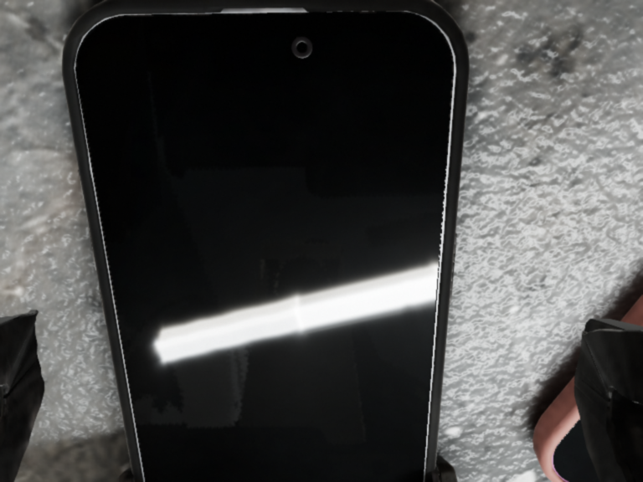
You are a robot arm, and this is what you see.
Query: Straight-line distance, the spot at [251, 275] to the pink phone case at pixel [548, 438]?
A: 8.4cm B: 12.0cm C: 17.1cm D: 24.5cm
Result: A
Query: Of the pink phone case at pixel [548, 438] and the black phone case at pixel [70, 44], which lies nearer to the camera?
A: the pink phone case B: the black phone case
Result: B
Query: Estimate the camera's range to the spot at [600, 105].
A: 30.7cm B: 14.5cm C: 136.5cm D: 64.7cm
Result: B
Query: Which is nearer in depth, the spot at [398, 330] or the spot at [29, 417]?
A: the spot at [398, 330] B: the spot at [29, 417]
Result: B
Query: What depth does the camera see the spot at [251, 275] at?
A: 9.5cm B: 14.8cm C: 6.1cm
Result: B
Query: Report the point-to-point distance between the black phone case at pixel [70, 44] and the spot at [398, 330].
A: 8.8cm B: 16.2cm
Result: A
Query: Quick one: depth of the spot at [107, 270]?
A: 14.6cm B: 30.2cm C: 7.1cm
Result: A
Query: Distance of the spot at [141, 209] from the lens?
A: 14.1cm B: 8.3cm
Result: A
